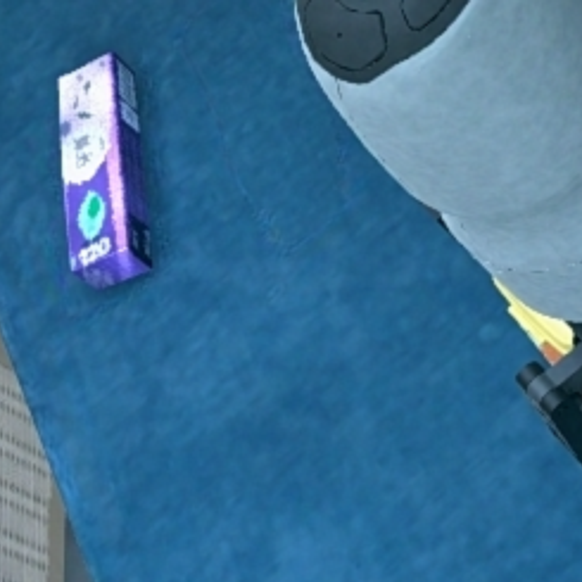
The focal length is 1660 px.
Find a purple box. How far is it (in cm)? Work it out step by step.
Position in the image: (112, 160)
Edges: (62, 175), (142, 167)
Size in pixels = sqrt((142 - 62)^2 + (175 - 167)^2) = 80 px
Real size ≈ 6.2 cm
Distance = focal length * real size / size in pixels = 1660 * 6.2 / 80 = 128.7 cm
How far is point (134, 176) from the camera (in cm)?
128.0
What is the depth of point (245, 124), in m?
1.260
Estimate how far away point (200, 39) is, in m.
1.314
